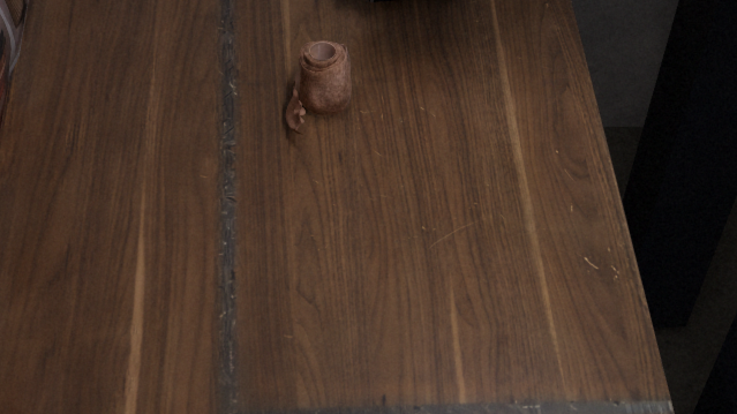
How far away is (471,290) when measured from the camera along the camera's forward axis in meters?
1.38

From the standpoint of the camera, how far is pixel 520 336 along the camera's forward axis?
1.34 meters

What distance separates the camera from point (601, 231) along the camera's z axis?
144.4 centimetres

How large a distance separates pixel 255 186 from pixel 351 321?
8.87 inches

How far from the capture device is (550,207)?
1.47 m

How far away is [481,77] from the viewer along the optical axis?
5.275 feet

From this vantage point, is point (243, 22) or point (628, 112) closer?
point (243, 22)

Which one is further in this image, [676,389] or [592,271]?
[676,389]

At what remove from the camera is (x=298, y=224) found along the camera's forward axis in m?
1.44

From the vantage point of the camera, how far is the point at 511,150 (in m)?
1.52

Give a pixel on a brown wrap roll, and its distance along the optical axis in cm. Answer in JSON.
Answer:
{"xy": [328, 80], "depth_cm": 150.9}

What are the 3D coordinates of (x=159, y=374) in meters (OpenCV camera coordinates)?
(-0.218, 0.175, 1.300)

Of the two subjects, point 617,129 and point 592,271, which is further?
point 617,129

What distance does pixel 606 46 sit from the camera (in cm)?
259.8

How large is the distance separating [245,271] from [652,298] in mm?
1169

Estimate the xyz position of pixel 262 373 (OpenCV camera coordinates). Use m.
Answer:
(-0.112, 0.175, 1.304)

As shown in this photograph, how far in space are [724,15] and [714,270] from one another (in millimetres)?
839

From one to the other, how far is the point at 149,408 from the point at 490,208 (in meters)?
0.46
